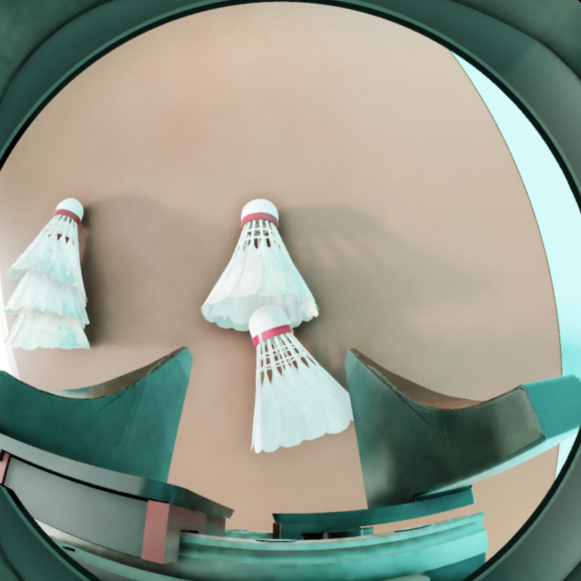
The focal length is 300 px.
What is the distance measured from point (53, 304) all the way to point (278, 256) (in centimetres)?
13.6

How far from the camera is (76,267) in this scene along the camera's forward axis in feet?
0.53

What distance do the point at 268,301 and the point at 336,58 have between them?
0.21 meters

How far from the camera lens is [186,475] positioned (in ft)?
0.59

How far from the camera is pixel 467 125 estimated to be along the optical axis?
19.4 centimetres

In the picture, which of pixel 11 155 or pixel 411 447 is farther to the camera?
pixel 11 155

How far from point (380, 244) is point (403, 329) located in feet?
0.19

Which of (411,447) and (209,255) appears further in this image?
(209,255)

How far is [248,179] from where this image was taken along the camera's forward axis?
189mm

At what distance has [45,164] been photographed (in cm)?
18.8

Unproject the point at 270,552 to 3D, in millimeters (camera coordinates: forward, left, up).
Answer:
(27, 2, -32)

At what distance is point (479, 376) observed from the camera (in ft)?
0.61

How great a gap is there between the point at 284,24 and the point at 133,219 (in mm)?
222

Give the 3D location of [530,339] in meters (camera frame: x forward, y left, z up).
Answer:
(0.187, -0.198, -0.037)

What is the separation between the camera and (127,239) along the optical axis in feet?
0.61

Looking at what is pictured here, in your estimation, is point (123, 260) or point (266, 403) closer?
point (266, 403)

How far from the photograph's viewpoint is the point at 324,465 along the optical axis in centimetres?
18.1
